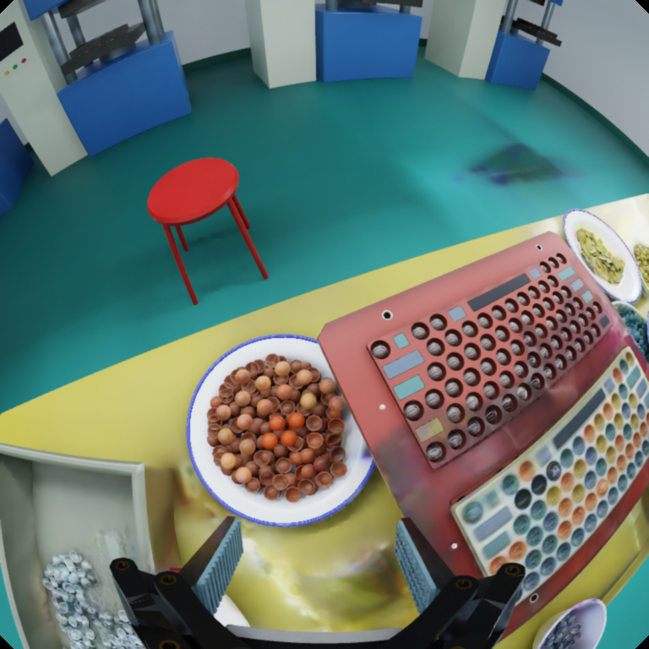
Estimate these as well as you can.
in the picture how much farther away the red board at (518, 323) is than the keyboard at (585, 484)
No need to be exact. approx. 3 inches
in the picture how much farther away the surface at (258, 248) is than the surface at (640, 430)
No need to be exact. approx. 46 inches
in the picture how much farther away the surface at (339, 530) is than the surface at (142, 509)
No need to be exact. approx. 2 inches
What's the depth to the surface at (507, 474)? No need to be exact. approx. 8 inches
How much distance separates the camera from the surface at (381, 417)? No need to be exact. approx. 9 inches
how about the surface at (365, 433), is it farther than 3.9 inches from the camera
(Y/N) Y
